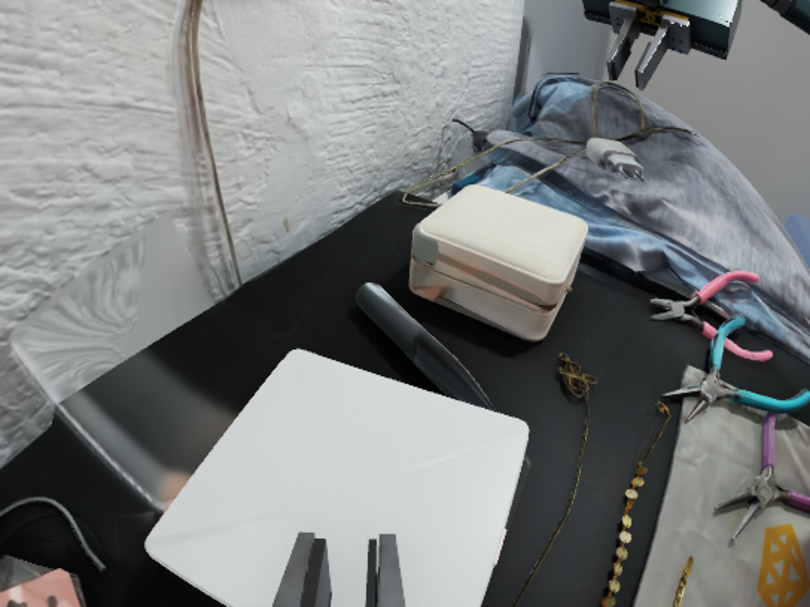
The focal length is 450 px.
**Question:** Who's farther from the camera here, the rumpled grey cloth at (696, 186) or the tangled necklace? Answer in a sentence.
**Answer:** The rumpled grey cloth, it's more distant.

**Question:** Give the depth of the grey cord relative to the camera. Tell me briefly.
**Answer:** Maybe 6.3 inches.

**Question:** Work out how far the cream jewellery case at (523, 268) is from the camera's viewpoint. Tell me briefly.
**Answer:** Somewhere near 9.4 inches.

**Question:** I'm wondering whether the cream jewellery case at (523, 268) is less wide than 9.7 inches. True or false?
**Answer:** True

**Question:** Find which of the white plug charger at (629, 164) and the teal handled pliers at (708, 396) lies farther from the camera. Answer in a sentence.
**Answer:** My answer is the white plug charger.

